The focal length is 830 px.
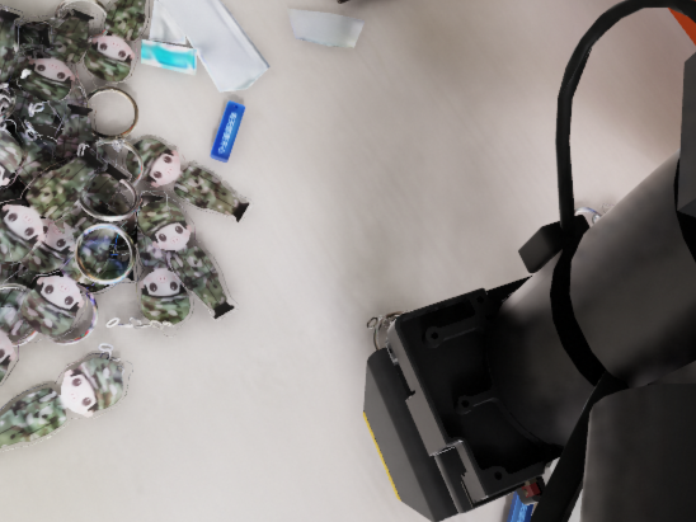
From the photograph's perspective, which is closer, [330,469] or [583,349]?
[583,349]

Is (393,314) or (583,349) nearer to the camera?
(583,349)

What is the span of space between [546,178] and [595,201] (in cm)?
2.7

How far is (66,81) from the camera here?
1.133 ft

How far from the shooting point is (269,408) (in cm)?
34.1

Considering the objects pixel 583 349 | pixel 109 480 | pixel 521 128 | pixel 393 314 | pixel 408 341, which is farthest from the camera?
pixel 521 128

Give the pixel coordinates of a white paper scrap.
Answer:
(307,29)

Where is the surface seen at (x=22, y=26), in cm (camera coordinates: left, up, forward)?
(14.4, 10.4, 35.9)

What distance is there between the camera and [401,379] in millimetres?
290

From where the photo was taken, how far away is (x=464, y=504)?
269mm

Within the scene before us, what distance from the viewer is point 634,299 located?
0.614ft

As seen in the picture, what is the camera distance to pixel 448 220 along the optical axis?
39.3 centimetres

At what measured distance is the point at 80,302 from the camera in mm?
322

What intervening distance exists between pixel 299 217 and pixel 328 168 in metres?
0.030

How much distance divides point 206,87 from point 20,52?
0.268 feet

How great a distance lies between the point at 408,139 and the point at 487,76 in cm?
6.1

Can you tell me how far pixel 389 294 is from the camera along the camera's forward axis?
372mm

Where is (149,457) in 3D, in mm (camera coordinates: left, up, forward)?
(77, -76, 322)
